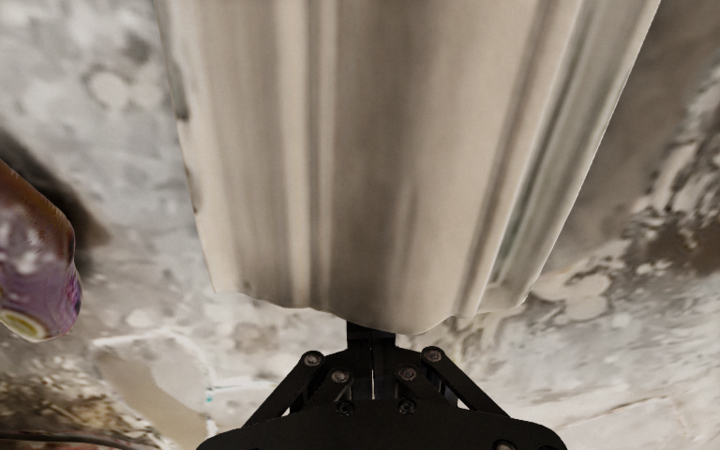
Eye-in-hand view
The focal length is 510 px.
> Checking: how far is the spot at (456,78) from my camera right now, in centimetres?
10.1 cm
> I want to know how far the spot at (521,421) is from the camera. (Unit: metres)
0.129 m
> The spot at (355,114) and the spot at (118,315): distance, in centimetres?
13.5 cm
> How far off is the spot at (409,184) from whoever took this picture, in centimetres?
11.8 cm
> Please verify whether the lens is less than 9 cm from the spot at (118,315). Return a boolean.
false
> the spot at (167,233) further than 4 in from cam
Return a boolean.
true
